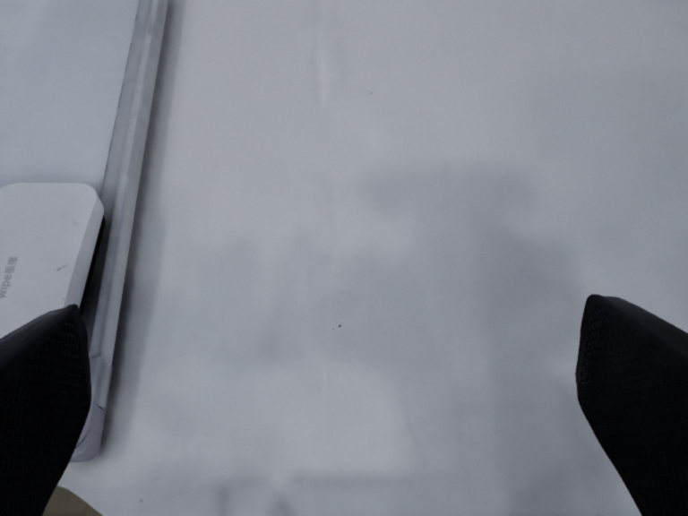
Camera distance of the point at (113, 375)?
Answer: about 0.303 metres
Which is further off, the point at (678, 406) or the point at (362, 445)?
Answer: the point at (362, 445)
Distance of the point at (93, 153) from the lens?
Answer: about 0.359 metres
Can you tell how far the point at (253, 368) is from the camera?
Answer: about 0.305 metres
